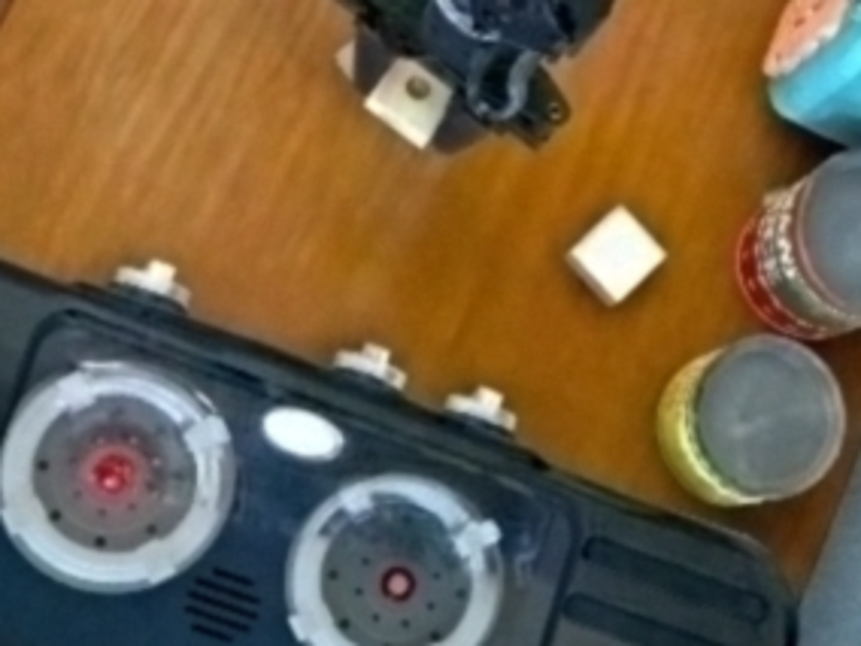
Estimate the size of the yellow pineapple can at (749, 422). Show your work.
Real size: about 8.1 cm
Opposite edges: (661, 452), (839, 393)
Size in the image = sqrt((839 - 661)^2 + (452 - 393)^2) = 188 px
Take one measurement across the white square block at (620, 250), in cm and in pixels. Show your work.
Real size: about 3.3 cm
Opposite edges: (587, 281), (643, 230)
Size in the image = sqrt((643 - 587)^2 + (281 - 230)^2) = 76 px
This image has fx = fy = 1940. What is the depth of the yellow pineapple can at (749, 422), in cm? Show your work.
Distance = focal length * real size / size in the image = 1940 * 8.1 / 188 = 83.6 cm
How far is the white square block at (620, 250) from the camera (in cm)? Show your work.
Distance = focal length * real size / size in the image = 1940 * 3.3 / 76 = 84.2 cm
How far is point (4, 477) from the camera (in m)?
0.723
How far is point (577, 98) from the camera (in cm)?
84.1
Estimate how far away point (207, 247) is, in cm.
79.7
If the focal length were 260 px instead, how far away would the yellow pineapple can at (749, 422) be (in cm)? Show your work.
Distance = focal length * real size / size in the image = 260 * 8.1 / 188 = 11.2 cm
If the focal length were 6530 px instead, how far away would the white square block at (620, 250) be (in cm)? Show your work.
Distance = focal length * real size / size in the image = 6530 * 3.3 / 76 = 283.5 cm
